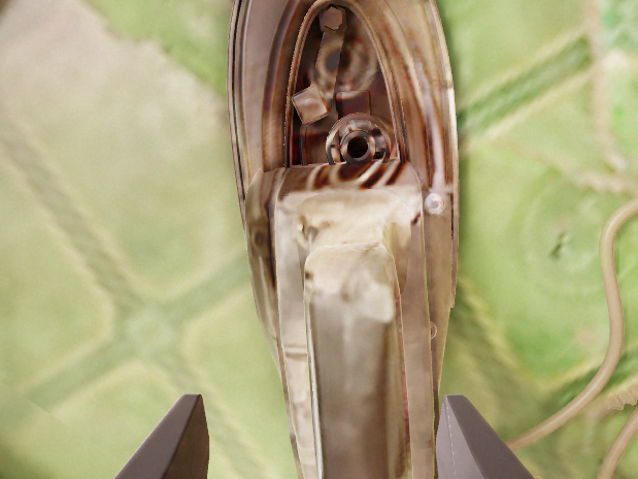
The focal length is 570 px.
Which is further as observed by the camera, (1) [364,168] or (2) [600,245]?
(2) [600,245]

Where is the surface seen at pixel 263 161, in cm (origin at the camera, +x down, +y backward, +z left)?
(-3.5, -25.1, 2.5)

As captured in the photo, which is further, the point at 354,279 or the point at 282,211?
the point at 282,211

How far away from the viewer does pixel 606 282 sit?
0.904 feet

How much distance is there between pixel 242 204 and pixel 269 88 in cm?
5.6

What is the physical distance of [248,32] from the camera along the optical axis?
9.71 inches

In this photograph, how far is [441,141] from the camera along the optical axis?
0.834ft

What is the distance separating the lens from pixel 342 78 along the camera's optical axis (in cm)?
24.9

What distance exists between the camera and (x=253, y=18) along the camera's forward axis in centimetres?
24.5

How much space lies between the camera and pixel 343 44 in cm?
24.6

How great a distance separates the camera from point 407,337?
0.743ft

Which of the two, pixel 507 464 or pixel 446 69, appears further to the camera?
pixel 446 69

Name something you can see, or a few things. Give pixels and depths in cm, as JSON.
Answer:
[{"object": "brown power cord", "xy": [617, 216], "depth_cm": 26.8}]

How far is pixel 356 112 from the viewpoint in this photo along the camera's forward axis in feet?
0.821

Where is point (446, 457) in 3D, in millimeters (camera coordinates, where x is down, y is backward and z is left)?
(34, -90, -20)

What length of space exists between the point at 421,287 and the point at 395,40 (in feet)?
0.335

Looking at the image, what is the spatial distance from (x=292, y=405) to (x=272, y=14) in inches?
6.58

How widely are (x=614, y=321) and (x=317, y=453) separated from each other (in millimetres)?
185
